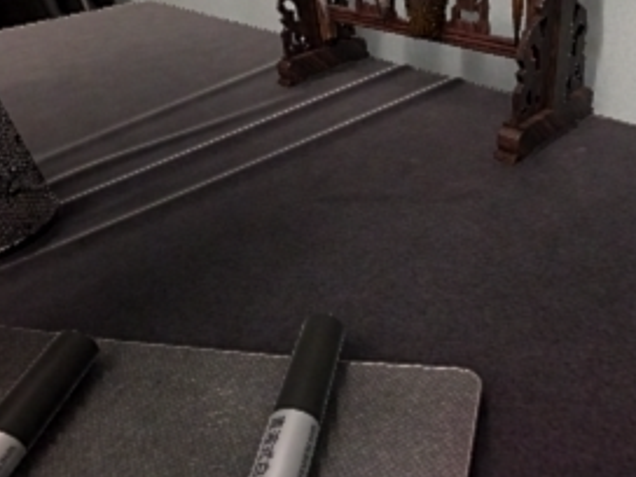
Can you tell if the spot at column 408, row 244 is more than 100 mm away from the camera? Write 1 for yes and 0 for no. 1
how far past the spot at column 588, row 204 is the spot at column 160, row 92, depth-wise 277 mm
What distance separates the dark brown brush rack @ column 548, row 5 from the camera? 310 mm
